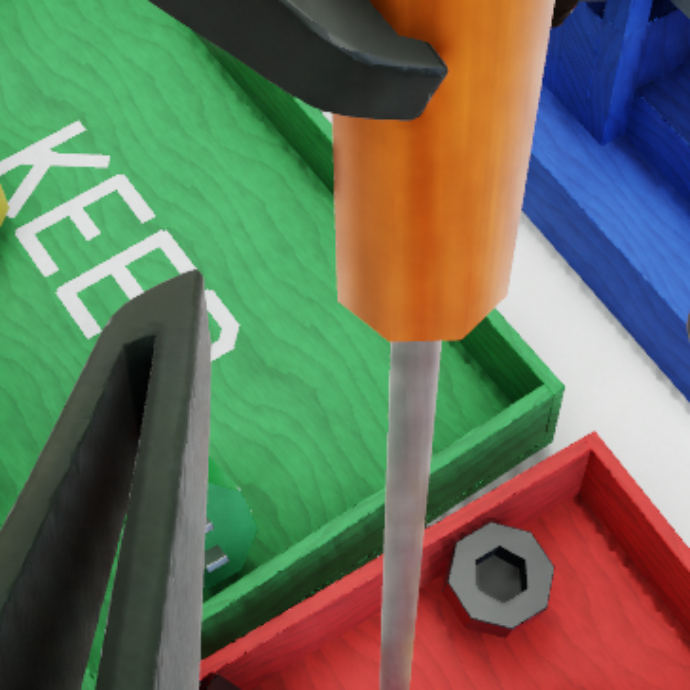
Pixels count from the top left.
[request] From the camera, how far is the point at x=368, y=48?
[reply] 116 mm.
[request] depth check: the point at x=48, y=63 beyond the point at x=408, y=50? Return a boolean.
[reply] True
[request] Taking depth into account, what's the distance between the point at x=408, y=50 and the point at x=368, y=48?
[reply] 3 mm.
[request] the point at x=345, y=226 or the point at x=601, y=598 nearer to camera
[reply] The point at x=345, y=226.
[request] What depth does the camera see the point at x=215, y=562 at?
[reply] 355 mm.
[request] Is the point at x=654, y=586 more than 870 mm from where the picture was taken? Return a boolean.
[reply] False
